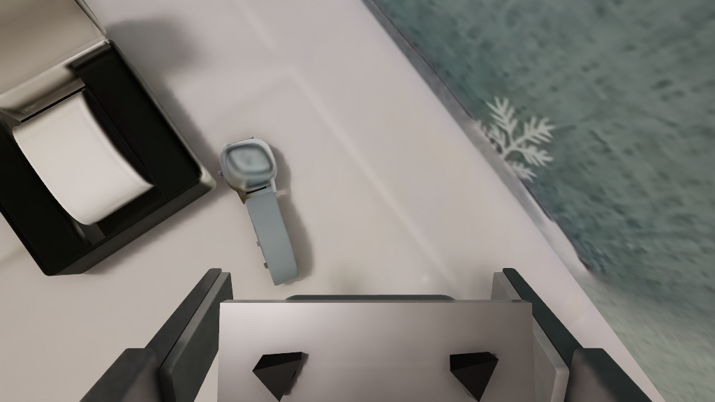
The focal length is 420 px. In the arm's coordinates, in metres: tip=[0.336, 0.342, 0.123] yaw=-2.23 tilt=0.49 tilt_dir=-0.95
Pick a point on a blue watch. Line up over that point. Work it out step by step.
Blue watch: pixel (235, 160)
Going straight down, the gripper lands at: (327, 276)
Error right in the image: about -0.062 m
Error up in the image: about 0.076 m
Image right, in the arm's axes = (cos(yaw), sin(yaw)) = (cos(-2.23), sin(-2.23)) = (-0.612, -0.790)
Image up, in the arm's axes = (-sin(yaw), cos(yaw)) = (0.790, -0.612)
Move = error right * image right + error up * image up = -0.062 * (-0.612, -0.790) + 0.076 * (0.790, -0.612) = (0.098, 0.002) m
Target = tip + move = (0.336, 0.342) + (0.098, 0.002) = (0.434, 0.344) m
Length of the move = sqrt(0.098^2 + 0.002^2) = 0.098 m
Already lined up (within 0.02 m)? 0.098 >= 0.02, so no
